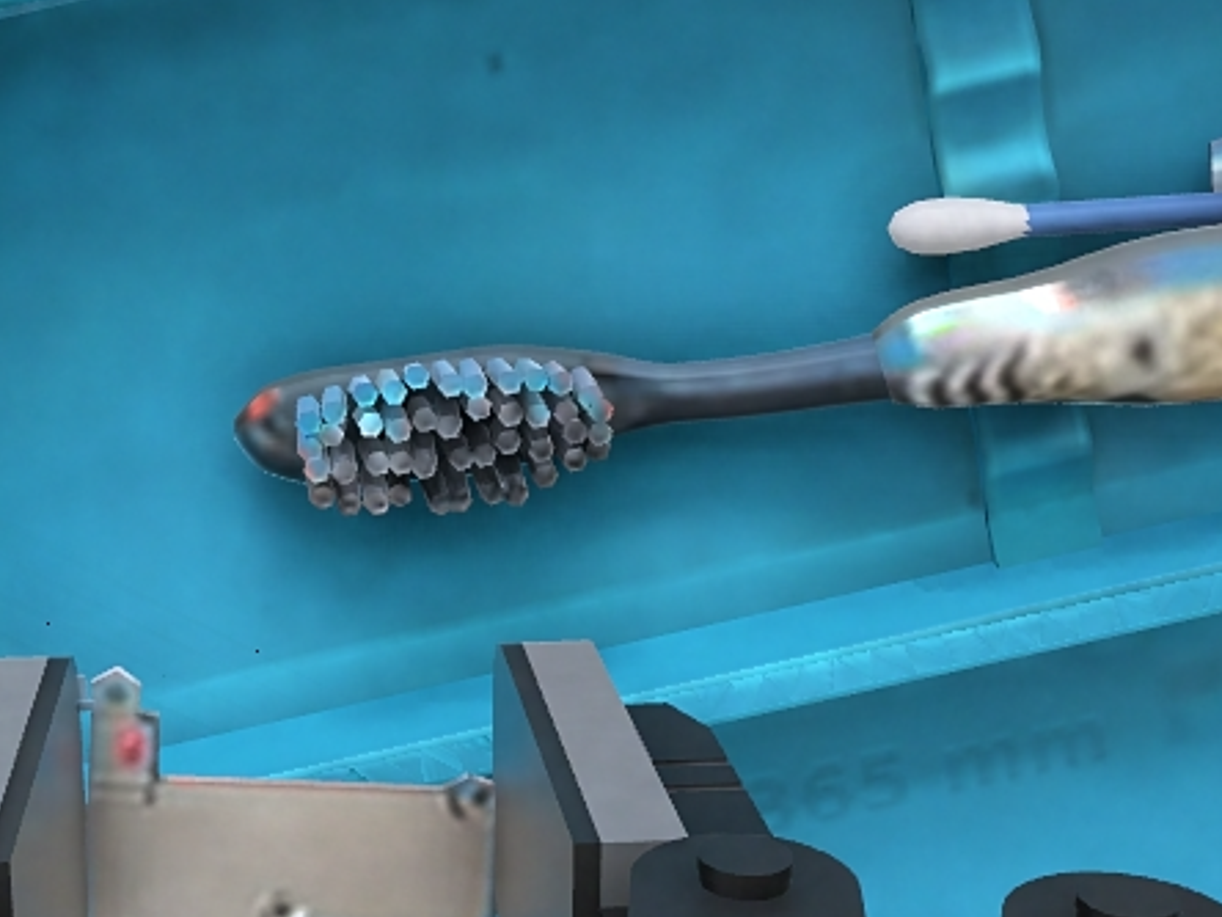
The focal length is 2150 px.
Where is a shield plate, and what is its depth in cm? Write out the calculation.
Position in the image: (240, 915)
Edges: (85, 823), (495, 842)
Size in the image = √((495 - 85)² + (842 - 823)²) = 410 px
True size ≈ 3.0 cm
Distance = focal length × true size / size in the image = 2150 × 3.0 / 410 = 15.7 cm
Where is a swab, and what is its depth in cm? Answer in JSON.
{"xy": [928, 221], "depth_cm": 19.3}
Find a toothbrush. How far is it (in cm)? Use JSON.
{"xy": [1171, 307], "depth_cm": 18.8}
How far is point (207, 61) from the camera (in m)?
0.193
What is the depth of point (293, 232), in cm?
19.8
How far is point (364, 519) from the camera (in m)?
0.205
